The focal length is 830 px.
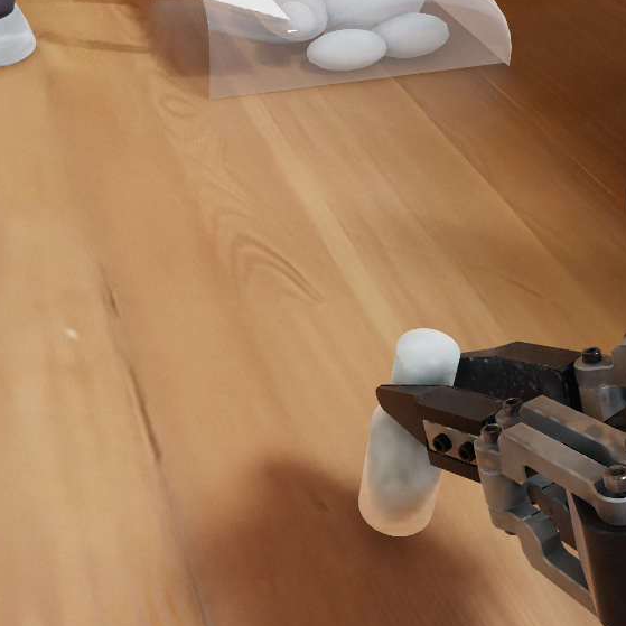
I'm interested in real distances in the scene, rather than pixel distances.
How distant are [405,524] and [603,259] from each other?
0.240m

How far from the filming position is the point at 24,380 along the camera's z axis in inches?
14.86

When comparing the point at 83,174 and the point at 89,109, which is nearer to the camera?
the point at 83,174

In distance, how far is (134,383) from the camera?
379 mm

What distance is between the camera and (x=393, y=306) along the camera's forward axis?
0.426 meters

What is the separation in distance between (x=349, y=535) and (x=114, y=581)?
3.53 inches

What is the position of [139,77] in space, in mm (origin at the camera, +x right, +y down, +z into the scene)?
(-124, -169, 599)

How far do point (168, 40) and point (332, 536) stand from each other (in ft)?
1.495

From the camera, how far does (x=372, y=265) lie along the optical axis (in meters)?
0.450

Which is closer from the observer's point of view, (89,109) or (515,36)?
(89,109)

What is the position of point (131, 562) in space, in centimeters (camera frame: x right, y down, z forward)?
(-6.8, 9.3, 31.1)

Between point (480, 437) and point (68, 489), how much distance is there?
19.7 cm

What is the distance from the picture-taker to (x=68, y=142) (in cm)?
52.9

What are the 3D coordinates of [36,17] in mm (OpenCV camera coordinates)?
(-220, -236, 667)

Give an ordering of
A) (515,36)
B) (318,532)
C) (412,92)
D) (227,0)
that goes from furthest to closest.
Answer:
(515,36) > (412,92) > (227,0) > (318,532)

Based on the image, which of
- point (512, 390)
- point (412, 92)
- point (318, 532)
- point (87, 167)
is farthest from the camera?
point (412, 92)

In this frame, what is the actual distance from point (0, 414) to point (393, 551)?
0.178 m

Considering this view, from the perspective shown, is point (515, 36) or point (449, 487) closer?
point (449, 487)

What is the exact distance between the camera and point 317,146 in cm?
54.0

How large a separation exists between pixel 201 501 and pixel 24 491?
71 mm

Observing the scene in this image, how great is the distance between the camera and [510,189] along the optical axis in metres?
0.511

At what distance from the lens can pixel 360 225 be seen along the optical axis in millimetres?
477

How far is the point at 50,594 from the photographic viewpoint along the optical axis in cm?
30.1
